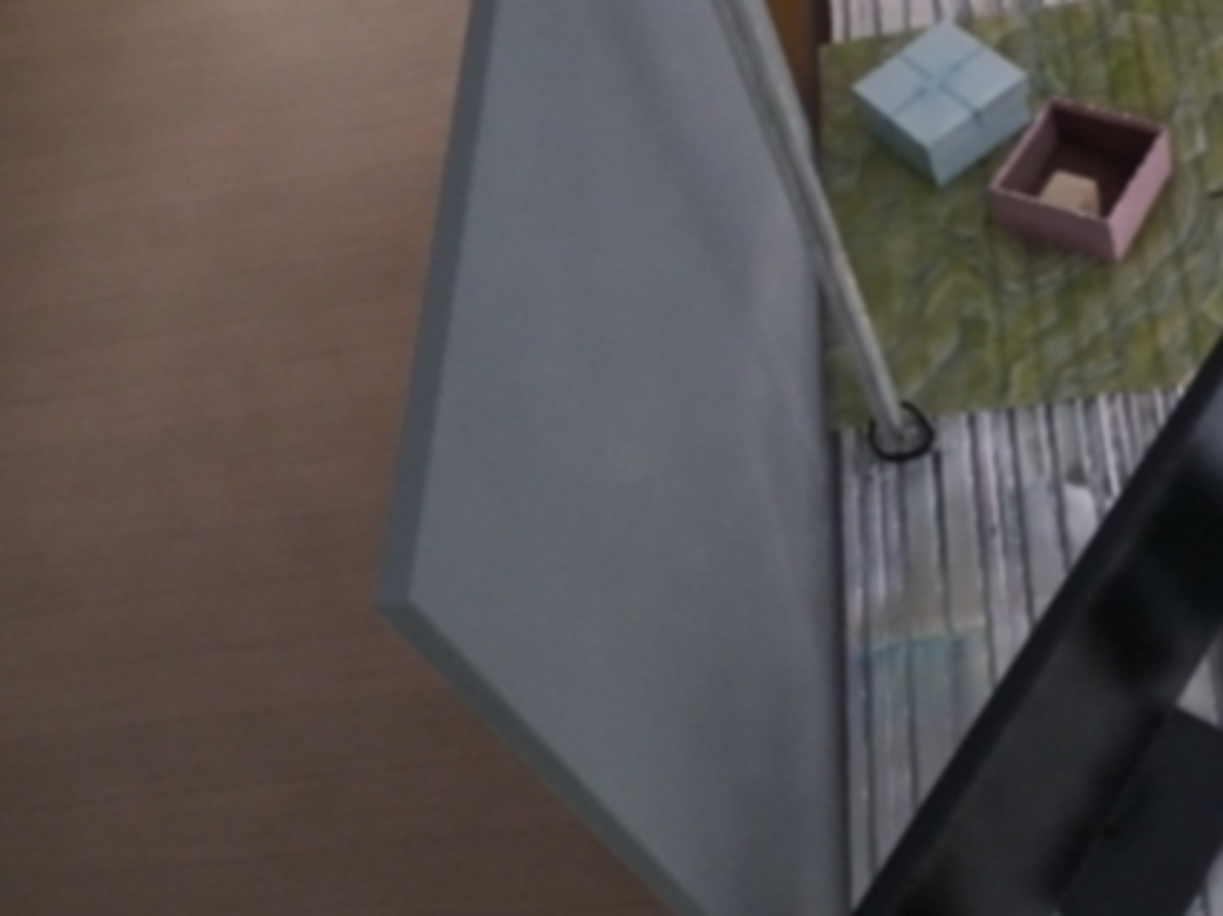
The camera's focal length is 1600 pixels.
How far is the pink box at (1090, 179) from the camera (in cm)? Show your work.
Physical span ~ 16.5 cm
Edges: (1010, 155), (1153, 198)
Span in the image = sqrt((1153 - 1010)**2 + (198 - 155)**2) = 149 px
Distance = focal length * physical span / span in the image = 1600 * 16.5 / 149 = 177.2 cm
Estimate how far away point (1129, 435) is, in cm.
163.2
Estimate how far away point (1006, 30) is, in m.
2.02
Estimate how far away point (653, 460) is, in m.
1.09
